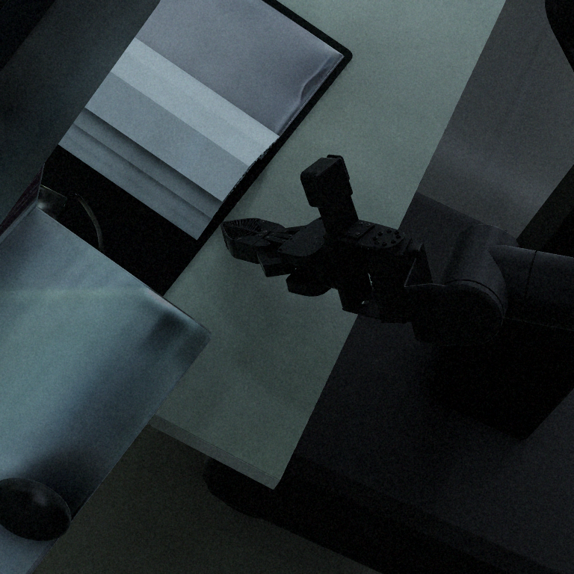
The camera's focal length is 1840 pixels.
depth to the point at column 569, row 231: 7.6ft
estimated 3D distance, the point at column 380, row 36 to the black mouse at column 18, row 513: 3.0ft
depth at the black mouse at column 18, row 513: 5.5ft
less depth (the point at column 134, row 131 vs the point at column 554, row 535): the point at column 134, row 131
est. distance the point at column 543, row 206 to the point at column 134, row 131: 2.1ft
